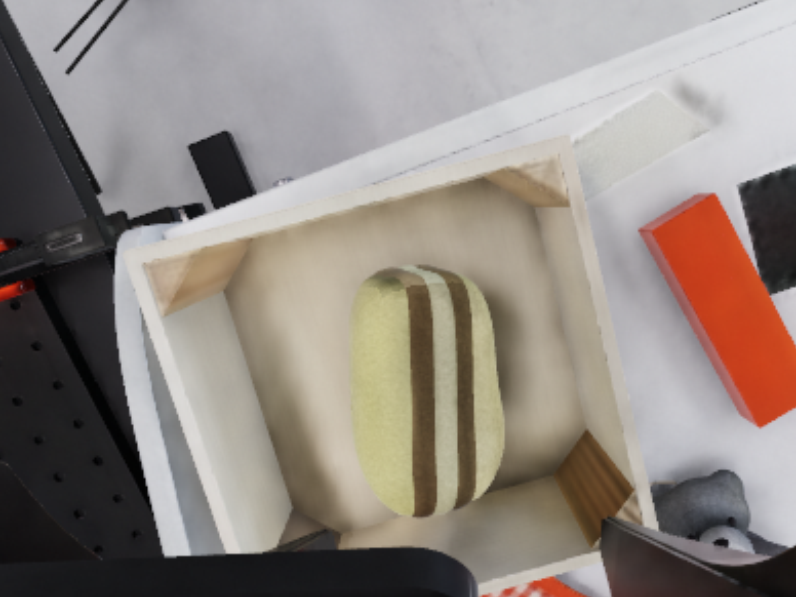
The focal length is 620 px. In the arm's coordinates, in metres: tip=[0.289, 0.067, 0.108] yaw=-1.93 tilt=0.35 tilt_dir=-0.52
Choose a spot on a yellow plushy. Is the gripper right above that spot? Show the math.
Yellow plushy: pixel (421, 343)
Where the gripper would land: (457, 463)
Offset right in the image: about -0.009 m
Offset up in the image: about 0.041 m
Image right, in the arm's axes = (cos(yaw), sin(yaw)) = (cos(-1.93), sin(-1.93)) = (-0.352, -0.936)
Image up, in the arm's axes = (-sin(yaw), cos(yaw)) = (0.936, -0.352)
Move = offset right * image right + offset up * image up = -0.009 * (-0.352, -0.936) + 0.041 * (0.936, -0.352) = (0.042, -0.006) m
New position = tip + move = (0.289, 0.067) + (0.042, -0.006) = (0.331, 0.061) m
Distance to move = sqrt(0.042^2 + (-0.006)^2) = 0.042 m
Lined up (within 0.02 m)? 0.042 >= 0.02, so no
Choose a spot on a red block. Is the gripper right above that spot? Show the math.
Red block: pixel (696, 251)
Where the gripper would land: (457, 463)
Offset right in the image: about 0.095 m
Offset up in the image: about 0.061 m
Image right, in the arm's axes = (cos(yaw), sin(yaw)) = (cos(-1.93), sin(-1.93)) = (-0.352, -0.936)
Image up, in the arm's axes = (-sin(yaw), cos(yaw)) = (0.936, -0.352)
Move = offset right * image right + offset up * image up = 0.095 * (-0.352, -0.936) + 0.061 * (0.936, -0.352) = (0.024, -0.110) m
New position = tip + move = (0.289, 0.067) + (0.024, -0.110) = (0.313, -0.043) m
Distance to move = sqrt(0.024^2 + (-0.110)^2) = 0.113 m
Lined up (within 0.02 m)? 0.113 >= 0.02, so no
